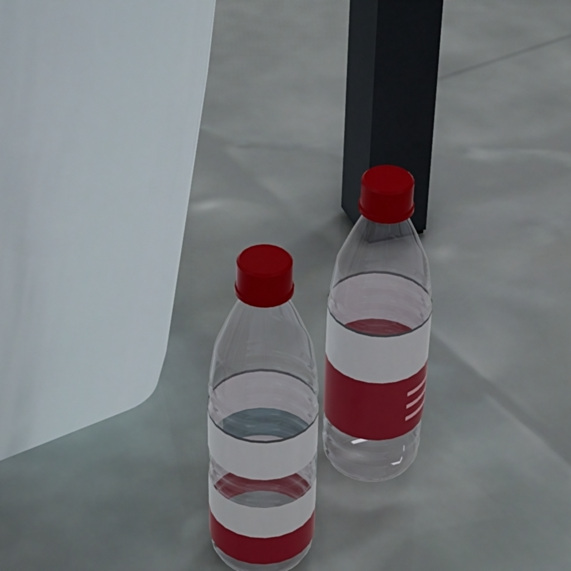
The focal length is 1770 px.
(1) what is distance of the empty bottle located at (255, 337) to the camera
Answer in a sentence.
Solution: The empty bottle located at (255, 337) sits about 97.4 cm away.
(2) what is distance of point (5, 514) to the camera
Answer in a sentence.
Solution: Point (5, 514) sits about 111.9 cm away.
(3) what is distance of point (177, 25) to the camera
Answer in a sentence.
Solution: Point (177, 25) sits about 97.4 cm away.
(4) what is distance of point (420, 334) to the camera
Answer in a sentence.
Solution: Point (420, 334) sits about 107.6 cm away.
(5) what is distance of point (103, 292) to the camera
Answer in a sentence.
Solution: Point (103, 292) sits about 109.5 cm away.
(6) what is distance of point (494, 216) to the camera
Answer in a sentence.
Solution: Point (494, 216) sits about 139.8 cm away.
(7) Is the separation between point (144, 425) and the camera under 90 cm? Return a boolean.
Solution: False
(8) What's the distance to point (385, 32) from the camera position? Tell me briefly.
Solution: Estimated at 125.5 cm.
